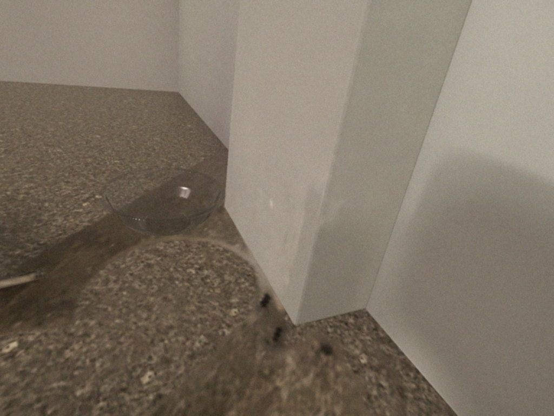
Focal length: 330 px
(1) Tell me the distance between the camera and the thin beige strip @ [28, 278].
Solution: That's 34.8 centimeters.
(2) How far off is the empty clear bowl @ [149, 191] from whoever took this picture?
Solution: Approximately 53.0 centimeters.
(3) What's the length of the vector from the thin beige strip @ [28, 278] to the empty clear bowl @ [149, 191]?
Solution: My estimate is 21.5 centimeters.
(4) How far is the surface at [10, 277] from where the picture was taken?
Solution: 33.9 centimeters.
